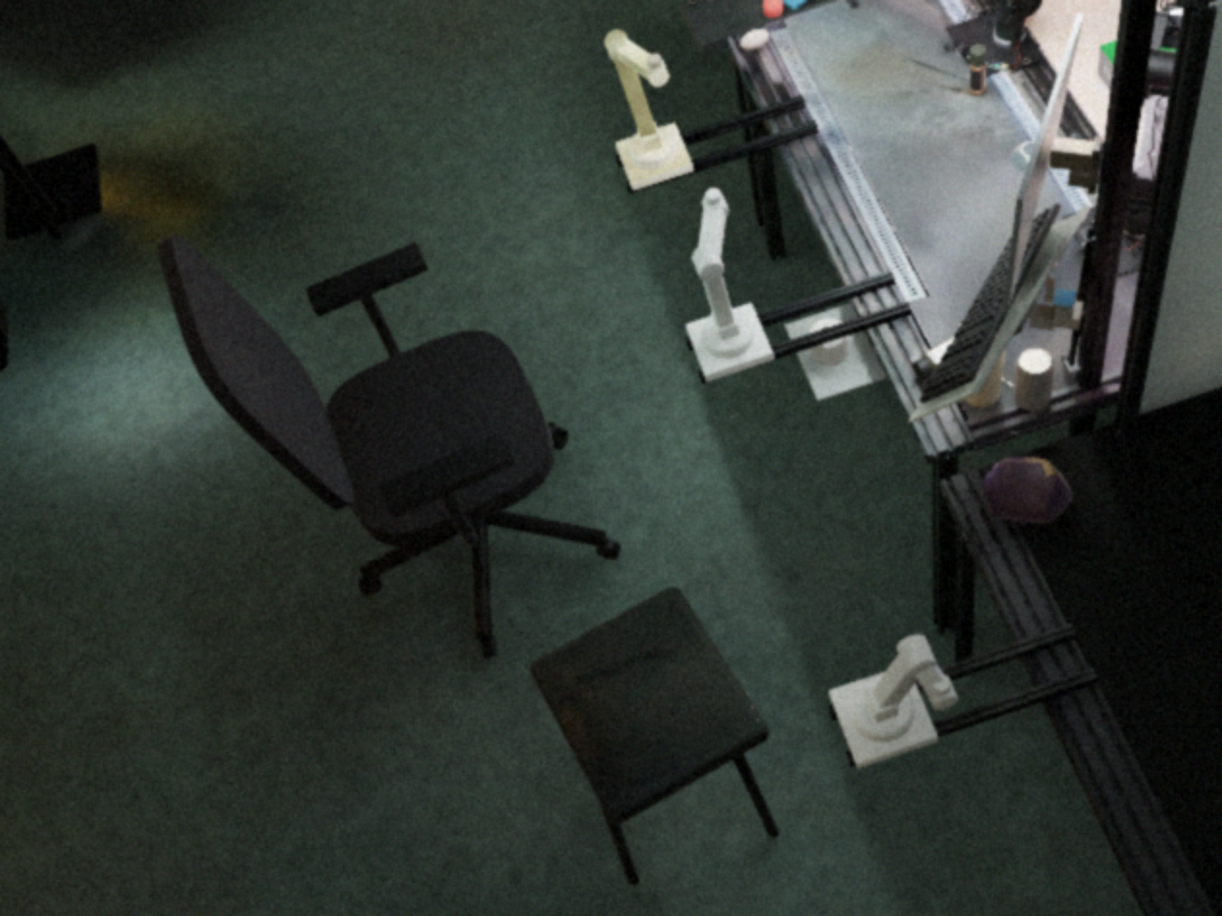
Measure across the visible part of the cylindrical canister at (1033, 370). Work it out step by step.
True size ~ 11.5 cm
Opposite edges: (1031, 410), (1035, 348)
Apparent size = sqrt((1035 - 1031)**2 + (410 - 348)**2) = 62 px
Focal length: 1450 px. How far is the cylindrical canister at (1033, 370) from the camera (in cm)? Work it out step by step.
Depth = focal length * true size / apparent size = 1450 * 11.5 / 62 = 269.0 cm
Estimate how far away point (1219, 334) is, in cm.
244.7
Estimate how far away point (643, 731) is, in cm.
271.8
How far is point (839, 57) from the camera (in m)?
3.187
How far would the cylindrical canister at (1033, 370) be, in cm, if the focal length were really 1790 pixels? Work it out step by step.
Depth = focal length * true size / apparent size = 1790 * 11.5 / 62 = 332.0 cm
